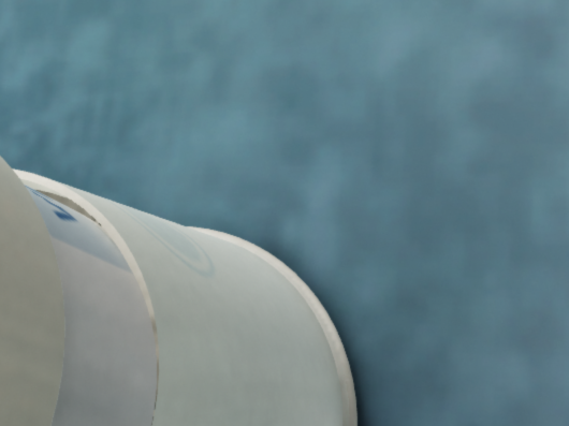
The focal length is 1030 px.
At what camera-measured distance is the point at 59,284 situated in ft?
0.310

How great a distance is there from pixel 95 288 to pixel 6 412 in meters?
0.024

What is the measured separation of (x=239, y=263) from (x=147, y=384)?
0.162 ft

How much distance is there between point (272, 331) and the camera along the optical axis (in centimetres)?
15.1

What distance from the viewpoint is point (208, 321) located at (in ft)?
0.428

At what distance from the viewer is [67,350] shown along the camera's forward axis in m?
0.098

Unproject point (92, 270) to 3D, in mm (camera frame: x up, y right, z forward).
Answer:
(-6, -20, 108)

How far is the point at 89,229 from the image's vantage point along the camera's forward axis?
118 mm

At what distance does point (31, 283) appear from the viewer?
8.9 cm

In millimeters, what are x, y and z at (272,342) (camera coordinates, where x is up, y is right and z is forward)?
(-19, -2, 149)

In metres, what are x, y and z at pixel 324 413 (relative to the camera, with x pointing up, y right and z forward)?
(-0.032, 0.006, 0.163)

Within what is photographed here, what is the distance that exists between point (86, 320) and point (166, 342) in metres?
0.017

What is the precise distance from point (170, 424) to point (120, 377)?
0.50 inches

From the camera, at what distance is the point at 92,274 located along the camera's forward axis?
0.108 meters

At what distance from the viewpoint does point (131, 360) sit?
0.110 m

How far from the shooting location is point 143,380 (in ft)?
0.366

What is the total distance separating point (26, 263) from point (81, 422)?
19 millimetres

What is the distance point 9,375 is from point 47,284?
0.010 meters
